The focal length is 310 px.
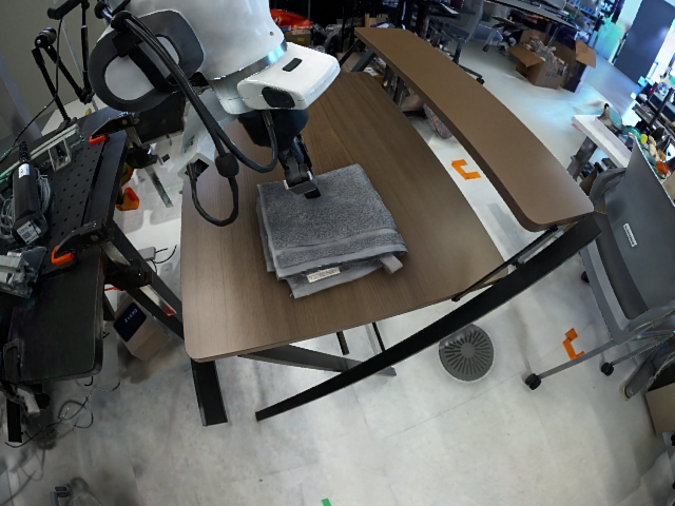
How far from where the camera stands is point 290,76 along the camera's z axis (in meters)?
0.237

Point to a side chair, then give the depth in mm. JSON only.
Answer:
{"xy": [639, 249], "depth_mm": 565}

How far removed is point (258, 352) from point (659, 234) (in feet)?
3.050

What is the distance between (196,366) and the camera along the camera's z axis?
0.902 m

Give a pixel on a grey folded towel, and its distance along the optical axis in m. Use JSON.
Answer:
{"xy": [362, 242], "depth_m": 0.395}

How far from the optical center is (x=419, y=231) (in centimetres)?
43.9

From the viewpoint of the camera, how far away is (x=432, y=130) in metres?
1.771

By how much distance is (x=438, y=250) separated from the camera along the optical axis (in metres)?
0.423

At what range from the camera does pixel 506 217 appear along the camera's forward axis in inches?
55.75

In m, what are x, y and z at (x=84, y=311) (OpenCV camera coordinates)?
(-0.295, 0.068, 0.278)

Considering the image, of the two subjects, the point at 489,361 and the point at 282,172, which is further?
the point at 489,361

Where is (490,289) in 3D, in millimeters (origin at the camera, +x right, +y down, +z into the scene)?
(218, 52, 407)

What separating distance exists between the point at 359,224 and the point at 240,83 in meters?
0.232

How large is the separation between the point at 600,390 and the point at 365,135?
142.6 centimetres

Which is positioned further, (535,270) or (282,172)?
(282,172)

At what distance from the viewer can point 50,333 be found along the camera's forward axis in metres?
0.256

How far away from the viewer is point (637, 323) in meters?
0.546

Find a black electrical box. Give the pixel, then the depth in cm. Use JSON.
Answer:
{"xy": [29, 218], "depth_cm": 28.5}

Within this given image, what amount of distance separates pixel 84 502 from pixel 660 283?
6.460ft

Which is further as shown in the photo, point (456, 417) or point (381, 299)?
point (456, 417)
